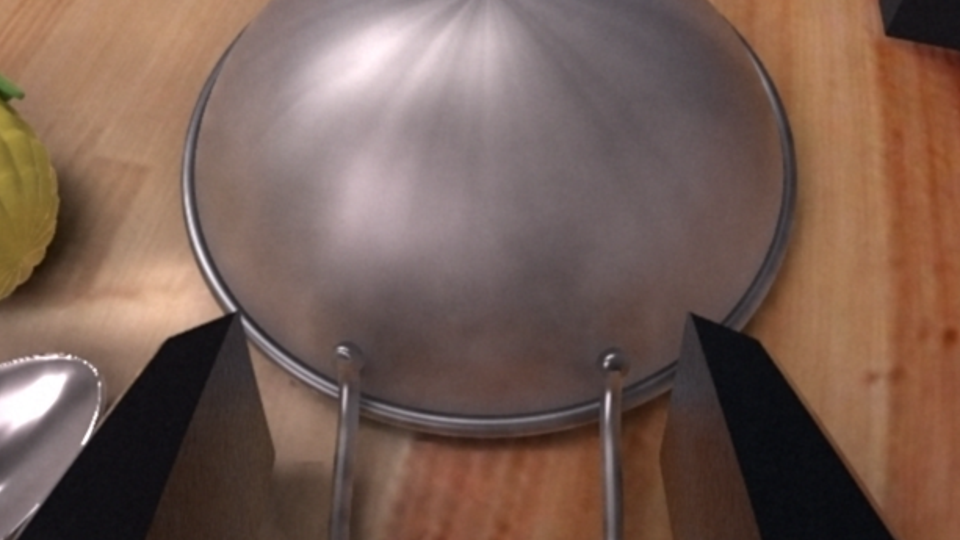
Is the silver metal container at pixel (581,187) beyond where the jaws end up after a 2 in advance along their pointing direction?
no

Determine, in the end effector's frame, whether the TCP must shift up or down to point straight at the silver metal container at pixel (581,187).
up

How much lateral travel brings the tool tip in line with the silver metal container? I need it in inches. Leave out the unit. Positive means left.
-0.6

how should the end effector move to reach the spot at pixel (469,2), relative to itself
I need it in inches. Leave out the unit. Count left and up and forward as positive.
+0.0, +1.4, +1.4

